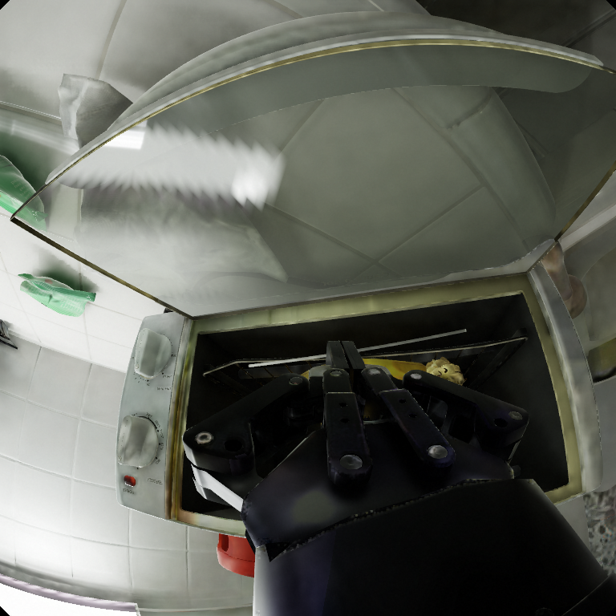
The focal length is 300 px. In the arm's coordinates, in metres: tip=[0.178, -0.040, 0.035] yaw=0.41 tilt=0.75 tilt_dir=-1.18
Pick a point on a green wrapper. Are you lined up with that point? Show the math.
Green wrapper: at (54, 292)
Spot straight below the gripper: (334, 286)
Error right in the image ≈ -0.268 m
Error up in the image ≈ -0.029 m
Image right, in the arm's axes = (cos(yaw), sin(yaw)) = (cos(0.41), sin(0.41)) = (0.917, 0.399)
Image up, in the arm's axes = (-sin(yaw), cos(yaw)) = (-0.399, 0.917)
Move = error right · image right + error up · image up = -0.268 · (0.917, 0.399) + (-0.029) · (-0.399, 0.917) = (-0.234, -0.134) m
New position = tip + move = (0.178, -0.040) + (-0.234, -0.134) = (-0.056, -0.174) m
Distance to move = √((-0.234)² + (-0.134)²) = 0.270 m
Lined up (within 0.02 m)? 0.270 ≥ 0.02, so no
